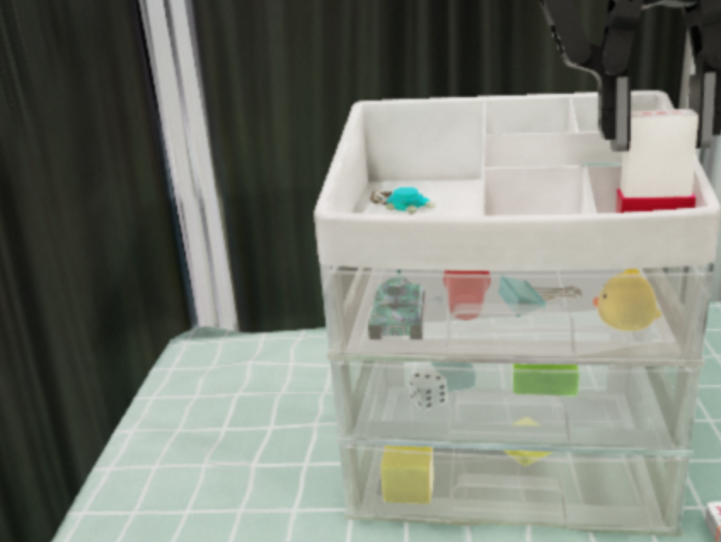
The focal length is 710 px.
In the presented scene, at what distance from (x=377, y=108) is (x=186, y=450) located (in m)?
0.294

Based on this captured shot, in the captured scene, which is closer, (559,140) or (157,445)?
(559,140)

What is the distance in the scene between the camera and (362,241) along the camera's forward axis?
0.384m

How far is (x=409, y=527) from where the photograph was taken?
454mm

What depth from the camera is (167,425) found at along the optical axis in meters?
0.579

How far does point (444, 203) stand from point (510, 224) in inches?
4.13

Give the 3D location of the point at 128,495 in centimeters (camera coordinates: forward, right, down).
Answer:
(50.6, -16.2, 15.7)

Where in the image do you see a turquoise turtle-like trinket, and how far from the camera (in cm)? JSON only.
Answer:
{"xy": [409, 201], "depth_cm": 44.9}

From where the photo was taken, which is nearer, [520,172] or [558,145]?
[520,172]

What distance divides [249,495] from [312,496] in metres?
0.044

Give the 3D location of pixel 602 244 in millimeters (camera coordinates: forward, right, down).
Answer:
(358, 125, -14)

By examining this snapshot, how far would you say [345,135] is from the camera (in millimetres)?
460

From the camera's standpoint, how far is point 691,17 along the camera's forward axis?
0.347 meters

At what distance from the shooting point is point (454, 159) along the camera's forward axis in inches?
19.75

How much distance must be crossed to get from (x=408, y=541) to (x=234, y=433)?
178 millimetres

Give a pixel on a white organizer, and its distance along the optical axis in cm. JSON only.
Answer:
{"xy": [512, 171], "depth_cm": 40.7}

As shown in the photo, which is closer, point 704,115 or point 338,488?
point 704,115

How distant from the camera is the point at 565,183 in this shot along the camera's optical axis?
40.5 cm

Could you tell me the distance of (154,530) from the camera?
1.548 feet
